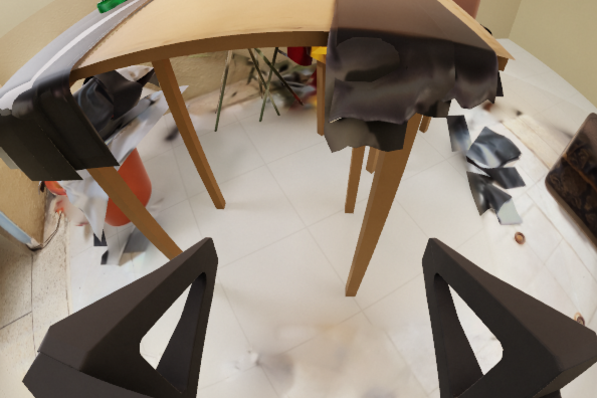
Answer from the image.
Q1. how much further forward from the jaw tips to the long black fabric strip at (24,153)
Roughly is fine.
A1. 6 inches.

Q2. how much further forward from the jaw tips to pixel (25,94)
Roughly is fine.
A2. 5 inches.

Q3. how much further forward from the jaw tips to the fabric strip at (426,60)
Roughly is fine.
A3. 5 inches.

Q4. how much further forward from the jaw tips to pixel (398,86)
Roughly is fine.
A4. 5 inches.

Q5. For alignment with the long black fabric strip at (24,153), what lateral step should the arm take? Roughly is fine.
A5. Left by 16 inches.

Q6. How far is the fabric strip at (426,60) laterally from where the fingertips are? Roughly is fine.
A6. Right by 3 inches.

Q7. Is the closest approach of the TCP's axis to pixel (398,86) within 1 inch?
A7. No.

